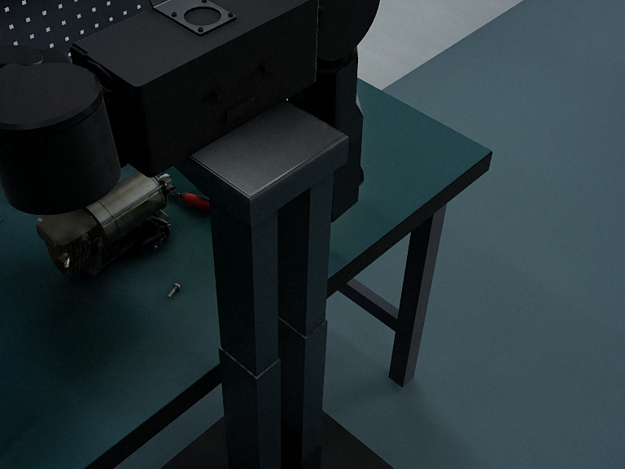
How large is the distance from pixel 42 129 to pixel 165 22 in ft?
0.67

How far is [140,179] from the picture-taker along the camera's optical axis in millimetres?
1376

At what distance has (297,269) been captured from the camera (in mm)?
1080

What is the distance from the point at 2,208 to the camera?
1516mm

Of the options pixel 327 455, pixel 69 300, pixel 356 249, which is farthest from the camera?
pixel 327 455

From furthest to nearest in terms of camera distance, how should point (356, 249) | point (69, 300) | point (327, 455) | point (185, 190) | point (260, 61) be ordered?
point (327, 455)
point (185, 190)
point (356, 249)
point (69, 300)
point (260, 61)

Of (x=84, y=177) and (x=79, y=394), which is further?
(x=79, y=394)

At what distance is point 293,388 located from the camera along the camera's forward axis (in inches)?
49.84

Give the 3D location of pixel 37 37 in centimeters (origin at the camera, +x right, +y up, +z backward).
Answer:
(-55.1, 39.4, -166.8)

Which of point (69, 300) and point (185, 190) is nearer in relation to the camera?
point (69, 300)

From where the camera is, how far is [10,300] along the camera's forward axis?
4.473 ft

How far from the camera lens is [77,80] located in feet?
2.66

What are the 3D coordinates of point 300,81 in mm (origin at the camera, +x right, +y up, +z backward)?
(-14, 182, -996)

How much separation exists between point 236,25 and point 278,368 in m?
0.48

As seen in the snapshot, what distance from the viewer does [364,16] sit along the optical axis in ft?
3.46

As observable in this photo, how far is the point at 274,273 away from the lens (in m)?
1.00

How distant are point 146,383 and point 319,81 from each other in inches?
20.61

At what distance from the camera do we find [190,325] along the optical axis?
133.7cm

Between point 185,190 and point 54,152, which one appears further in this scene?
point 185,190

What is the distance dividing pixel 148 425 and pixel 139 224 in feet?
1.16

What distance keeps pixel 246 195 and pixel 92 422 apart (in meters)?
0.52

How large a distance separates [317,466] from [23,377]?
1.708 feet

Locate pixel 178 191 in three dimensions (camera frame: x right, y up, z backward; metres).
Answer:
(-0.250, 0.080, -1.562)
